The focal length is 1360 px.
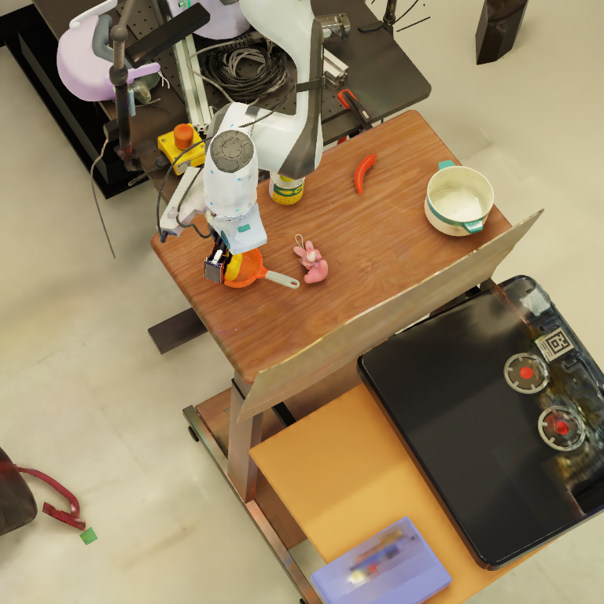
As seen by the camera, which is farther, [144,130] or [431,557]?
[144,130]

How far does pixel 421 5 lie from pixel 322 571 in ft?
6.566

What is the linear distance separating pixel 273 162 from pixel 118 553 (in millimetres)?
1158

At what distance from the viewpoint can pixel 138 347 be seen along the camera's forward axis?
10.583 ft

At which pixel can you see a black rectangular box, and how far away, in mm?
(472, 385), 2495 mm

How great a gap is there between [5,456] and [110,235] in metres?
0.660

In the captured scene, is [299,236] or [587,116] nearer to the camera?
[299,236]

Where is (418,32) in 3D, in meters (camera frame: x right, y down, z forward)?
(0.324, -0.747, 3.767)

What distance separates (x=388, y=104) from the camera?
2731mm

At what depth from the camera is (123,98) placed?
8.043ft

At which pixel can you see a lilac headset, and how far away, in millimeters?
(90,29), 2675 millimeters

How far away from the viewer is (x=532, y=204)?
3510mm

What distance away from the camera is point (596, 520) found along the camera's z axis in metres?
3.093

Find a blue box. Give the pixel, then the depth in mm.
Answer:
(396, 569), 2332 mm

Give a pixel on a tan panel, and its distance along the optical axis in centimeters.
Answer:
(399, 312), 242.1 centimeters

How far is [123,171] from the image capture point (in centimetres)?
334.1

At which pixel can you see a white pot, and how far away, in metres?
[454,196], 2.574 metres

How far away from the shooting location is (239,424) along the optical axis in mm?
2696

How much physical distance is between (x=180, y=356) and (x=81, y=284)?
0.312 metres

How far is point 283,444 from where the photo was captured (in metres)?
2.464

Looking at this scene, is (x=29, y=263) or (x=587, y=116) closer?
(x=29, y=263)

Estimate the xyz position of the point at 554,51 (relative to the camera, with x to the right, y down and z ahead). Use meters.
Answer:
(0.699, -0.695, 3.768)

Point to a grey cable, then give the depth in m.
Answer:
[237,57], 2.736 m
